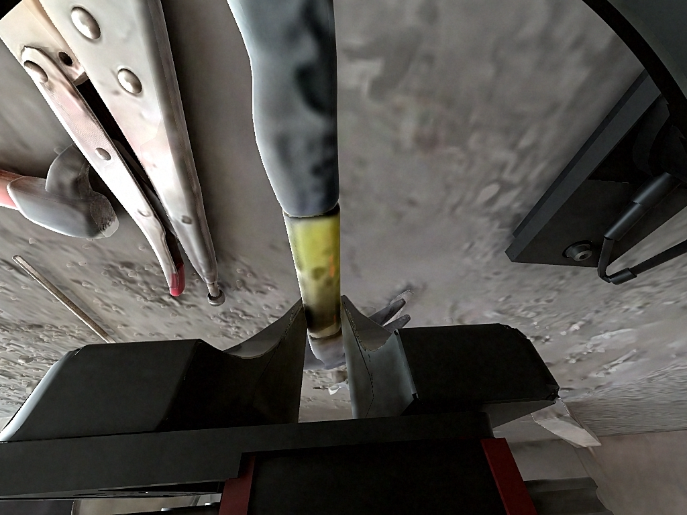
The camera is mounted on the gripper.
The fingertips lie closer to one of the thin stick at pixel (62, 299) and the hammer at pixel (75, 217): the hammer.
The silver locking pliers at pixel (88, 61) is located 13.8 cm from the end effector's fingertips.
